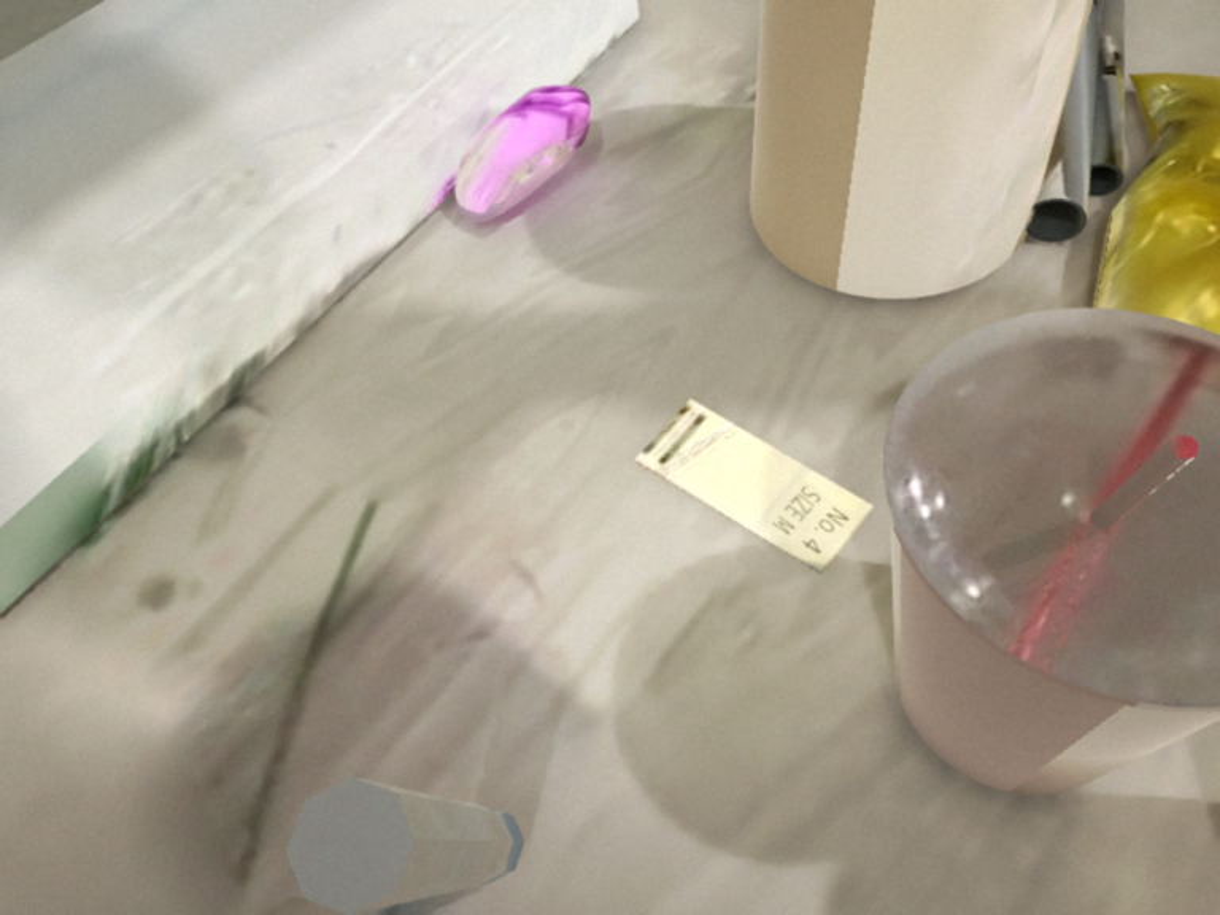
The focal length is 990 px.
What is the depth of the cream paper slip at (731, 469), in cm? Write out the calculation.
Physical size ~ 9.2 cm
Edges: (664, 428), (846, 539)
Size in the image = sqrt((846 - 664)**2 + (539 - 428)**2) = 213 px
Depth = focal length * physical size / size in the image = 990 * 9.2 / 213 = 42.8 cm
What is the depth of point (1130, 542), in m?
0.23
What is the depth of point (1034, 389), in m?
0.26
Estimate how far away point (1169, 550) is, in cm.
23.2
